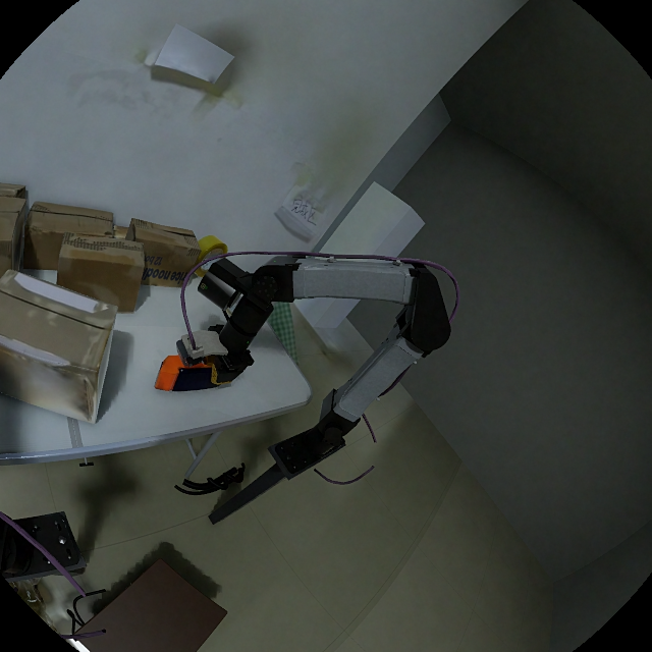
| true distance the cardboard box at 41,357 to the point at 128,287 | 30.6cm |
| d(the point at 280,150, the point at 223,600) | 157.8cm |
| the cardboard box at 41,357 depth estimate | 21.8cm |
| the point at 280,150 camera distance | 75.2cm |
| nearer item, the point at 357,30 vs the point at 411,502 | the point at 357,30 |
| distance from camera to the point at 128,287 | 49.1cm |
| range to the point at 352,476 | 155.7cm |
